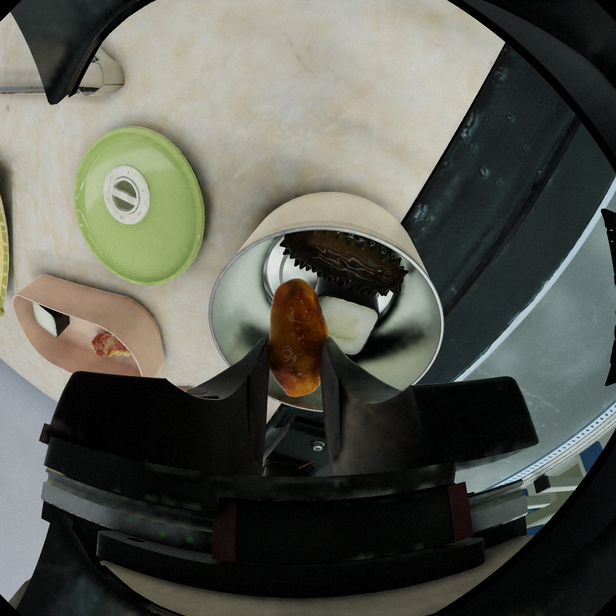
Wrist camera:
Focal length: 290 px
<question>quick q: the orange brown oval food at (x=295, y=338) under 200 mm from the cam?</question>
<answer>Yes</answer>
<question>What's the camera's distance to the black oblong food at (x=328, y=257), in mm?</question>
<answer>149</answer>
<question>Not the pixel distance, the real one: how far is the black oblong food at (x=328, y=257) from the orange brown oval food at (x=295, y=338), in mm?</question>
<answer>46</answer>
